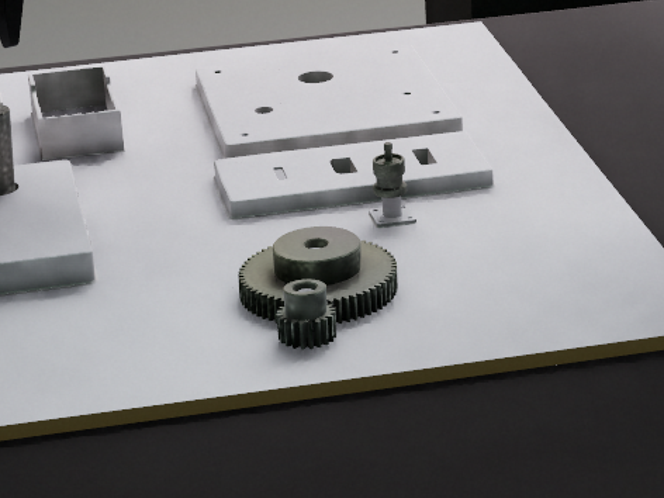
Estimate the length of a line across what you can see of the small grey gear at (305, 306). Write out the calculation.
True size ≈ 2.6 cm
Endpoints: (303, 279), (309, 347)
Apparent size = √((309 - 303)² + (347 - 279)²) = 68 px
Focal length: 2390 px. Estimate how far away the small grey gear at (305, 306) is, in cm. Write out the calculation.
Distance = focal length × true size / apparent size = 2390 × 2.6 / 68 = 91.4 cm
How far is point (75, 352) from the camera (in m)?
0.907
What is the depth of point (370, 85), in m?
1.152
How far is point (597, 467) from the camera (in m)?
0.818
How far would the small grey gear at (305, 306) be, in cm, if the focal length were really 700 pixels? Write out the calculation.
Distance = focal length × true size / apparent size = 700 × 2.6 / 68 = 26.8 cm
